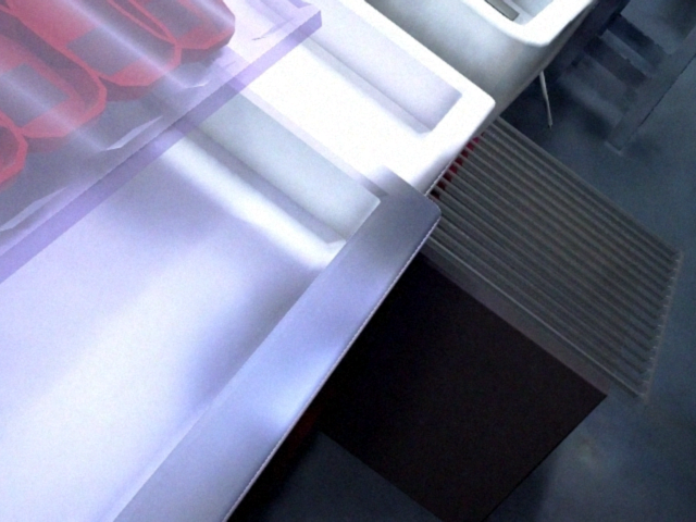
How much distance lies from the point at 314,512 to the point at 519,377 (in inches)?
11.83

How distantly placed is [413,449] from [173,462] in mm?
1413

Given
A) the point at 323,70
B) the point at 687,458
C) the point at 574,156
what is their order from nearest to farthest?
1. the point at 323,70
2. the point at 687,458
3. the point at 574,156

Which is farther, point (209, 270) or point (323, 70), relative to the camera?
point (323, 70)

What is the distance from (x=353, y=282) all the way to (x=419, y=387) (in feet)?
4.214

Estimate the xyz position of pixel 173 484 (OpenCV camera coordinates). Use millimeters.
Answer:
(-33, 43, 245)

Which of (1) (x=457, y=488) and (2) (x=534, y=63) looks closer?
(2) (x=534, y=63)

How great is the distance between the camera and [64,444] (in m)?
0.268

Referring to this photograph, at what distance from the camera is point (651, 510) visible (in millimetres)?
1953

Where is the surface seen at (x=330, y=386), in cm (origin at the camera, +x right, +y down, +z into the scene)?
(-1.8, 12.6, 127.8)

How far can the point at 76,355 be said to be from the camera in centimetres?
28.8

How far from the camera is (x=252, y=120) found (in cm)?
36.9

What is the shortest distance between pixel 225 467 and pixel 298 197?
13.3 centimetres

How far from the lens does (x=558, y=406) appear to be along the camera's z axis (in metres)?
1.544

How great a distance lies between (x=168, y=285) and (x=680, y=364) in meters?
2.120

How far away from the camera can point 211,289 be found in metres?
0.330

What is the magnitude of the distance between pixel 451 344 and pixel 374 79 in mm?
1057

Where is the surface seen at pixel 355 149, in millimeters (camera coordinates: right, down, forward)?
(2, -33, 374)

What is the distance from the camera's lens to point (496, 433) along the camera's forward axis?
62.61 inches

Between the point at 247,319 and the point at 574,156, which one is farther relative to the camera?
the point at 574,156

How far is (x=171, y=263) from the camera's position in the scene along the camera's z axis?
0.329 m

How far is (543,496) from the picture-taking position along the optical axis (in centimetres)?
183.4

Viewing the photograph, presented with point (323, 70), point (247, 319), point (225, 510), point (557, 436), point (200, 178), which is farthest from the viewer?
point (557, 436)
